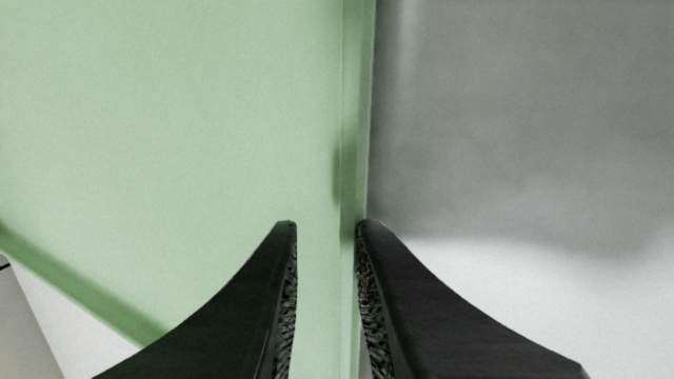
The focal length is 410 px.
The picture puts the point at <190, 268> at a depth of 20.3 cm.
The picture puts the point at <493, 333> at a depth of 6.5 cm.
The picture puts the point at <513, 284> at a depth of 11.4 cm.
The picture puts the point at <608, 146> at a depth of 8.9 cm.
The picture puts the point at <625, 345> at a depth of 10.4 cm.
The picture puts the point at <577, 288> at a depth of 10.5 cm.
Measured point to point, the point at <190, 268> and the point at <608, 146> are 18.1 cm apart.
Taking depth into account, the point at <273, 185> and the point at <513, 284> are 8.4 cm apart.
